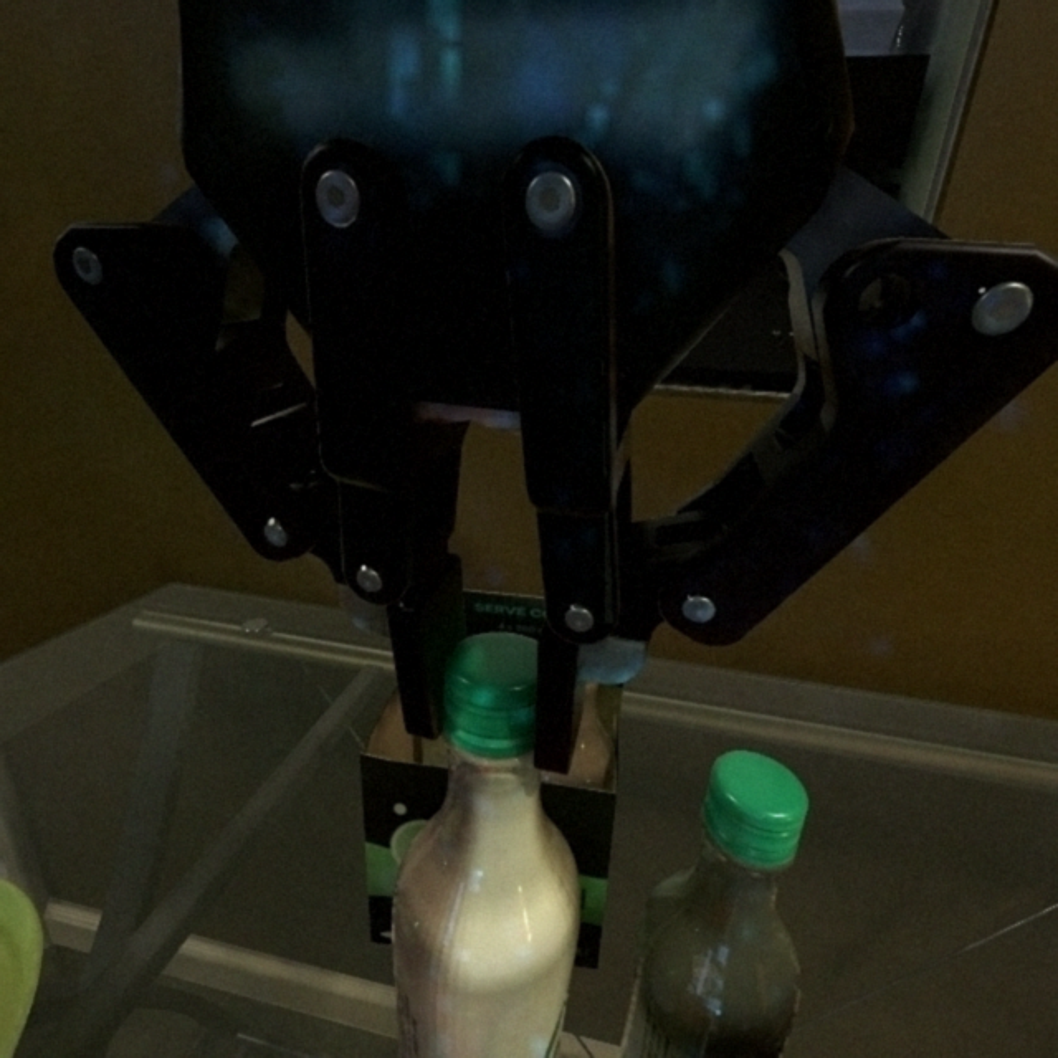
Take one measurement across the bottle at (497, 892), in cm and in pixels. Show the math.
True span ≈ 4.6 cm
Edge pixels: (393, 892), (580, 892)
Span in the image = 580 - 393 = 187 px
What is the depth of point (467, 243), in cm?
6.5
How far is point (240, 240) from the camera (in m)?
0.073
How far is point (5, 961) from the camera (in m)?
0.230
